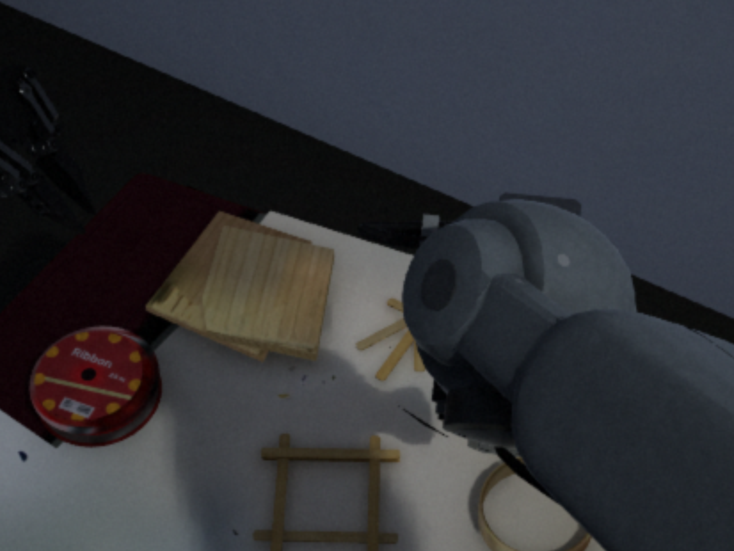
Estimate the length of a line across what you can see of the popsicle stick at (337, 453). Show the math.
Physical span ≈ 11.2 cm
Edges: (261, 452), (399, 454)
Apparent span = √((399 - 261)² + (454 - 452)²) = 138 px
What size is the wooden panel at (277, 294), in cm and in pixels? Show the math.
Physical span ≈ 11.0 cm
Edges: (208, 280), (326, 305)
Apparent span = √((326 - 208)² + (305 - 280)²) = 121 px
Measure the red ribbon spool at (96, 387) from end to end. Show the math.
Physical span ≈ 10.9 cm
Edges: (30, 387), (161, 387)
Apparent span = 161 - 30 = 131 px
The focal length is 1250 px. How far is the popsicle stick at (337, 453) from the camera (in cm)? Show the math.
Distance from the camera = focal length × physical span / apparent span = 1250 × 11.2 / 138 = 101.4 cm
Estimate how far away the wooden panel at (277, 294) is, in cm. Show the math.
Distance from the camera = focal length × physical span / apparent span = 1250 × 11.0 / 121 = 113.6 cm
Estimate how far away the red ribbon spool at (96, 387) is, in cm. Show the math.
Distance from the camera = focal length × physical span / apparent span = 1250 × 10.9 / 131 = 104.0 cm
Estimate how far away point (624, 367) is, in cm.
42.7
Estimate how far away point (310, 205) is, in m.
2.12
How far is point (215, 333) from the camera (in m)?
1.07
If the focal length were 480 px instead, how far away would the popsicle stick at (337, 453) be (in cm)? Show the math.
Distance from the camera = focal length × physical span / apparent span = 480 × 11.2 / 138 = 39.0 cm
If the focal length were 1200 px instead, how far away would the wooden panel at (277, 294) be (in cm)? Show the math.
Distance from the camera = focal length × physical span / apparent span = 1200 × 11.0 / 121 = 109.1 cm
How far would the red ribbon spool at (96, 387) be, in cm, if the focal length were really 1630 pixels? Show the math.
Distance from the camera = focal length × physical span / apparent span = 1630 × 10.9 / 131 = 135.6 cm
